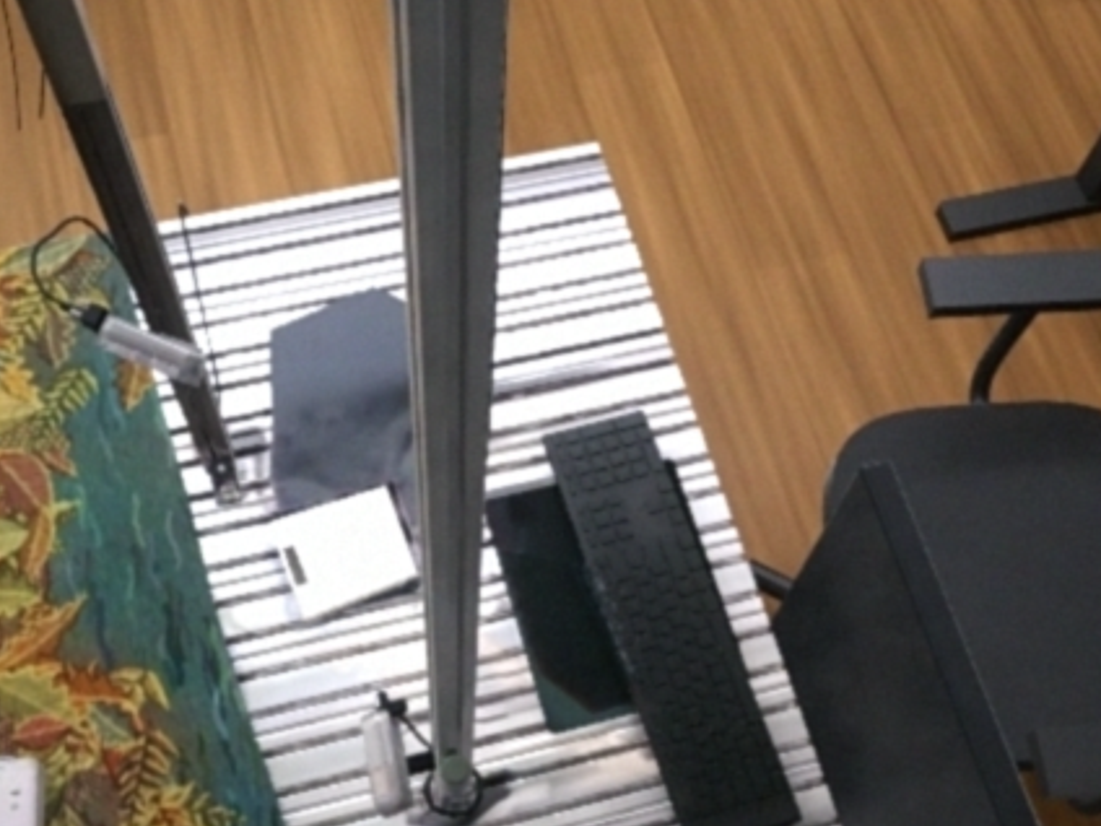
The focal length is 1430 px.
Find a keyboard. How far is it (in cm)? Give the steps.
Location: (710, 744)
Edges: (615, 648), (721, 610)
Span in the image = √((721 − 615)² + (648 − 610)²) = 113 px
True span ≈ 11.4 cm
Depth = focal length × true span / span in the image = 1430 × 11.4 / 113 = 144.3 cm
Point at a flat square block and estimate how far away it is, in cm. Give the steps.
Location: (341, 546)
Edges: (285, 573), (402, 533)
Span in the image = √((402 − 285)² + (573 − 533)²) = 124 px
True span ≈ 12.2 cm
Depth = focal length × true span / span in the image = 1430 × 12.2 / 124 = 140.7 cm
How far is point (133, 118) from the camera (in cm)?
256.4
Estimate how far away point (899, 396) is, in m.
2.429
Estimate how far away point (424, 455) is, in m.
0.665
